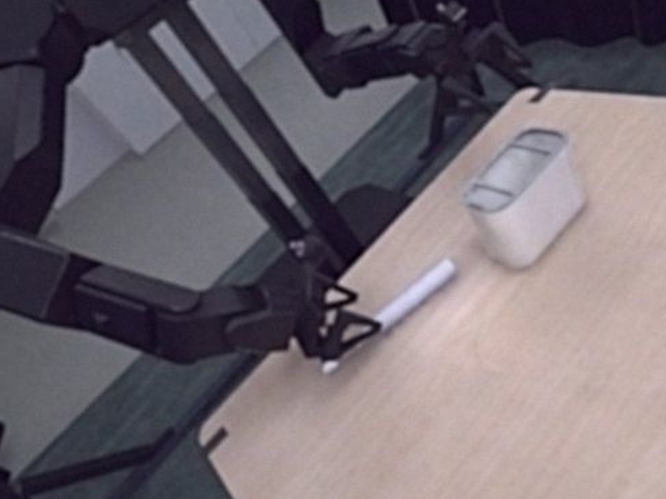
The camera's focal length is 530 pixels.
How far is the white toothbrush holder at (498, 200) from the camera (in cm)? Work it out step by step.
Actual size ≈ 15.4 cm
Edge pixels: (483, 240), (571, 148)
Apparent size = √((571 - 483)² + (240 - 148)²) = 127 px
Distance = focal length · actual size / apparent size = 530 · 15.4 / 127 = 64.3 cm
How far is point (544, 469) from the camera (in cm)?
50.7
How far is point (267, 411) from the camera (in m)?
0.73
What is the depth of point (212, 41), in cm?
103.2
